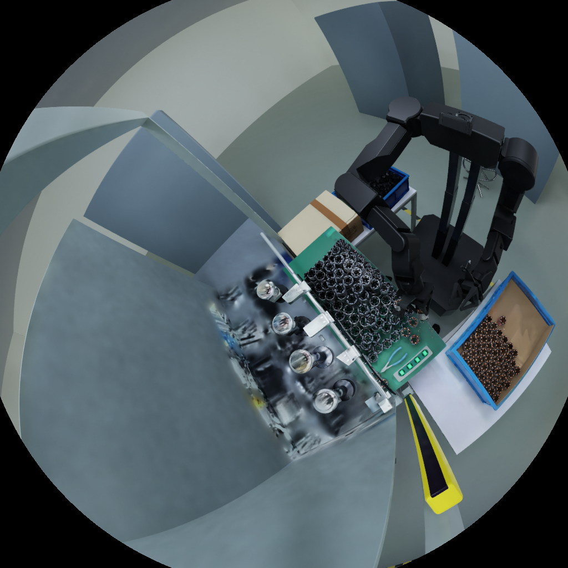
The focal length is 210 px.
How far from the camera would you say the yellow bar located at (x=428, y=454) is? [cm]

approx. 13.2 cm

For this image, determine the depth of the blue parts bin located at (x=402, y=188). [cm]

approx. 103.5 cm

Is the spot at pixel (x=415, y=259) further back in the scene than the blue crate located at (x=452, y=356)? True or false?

false

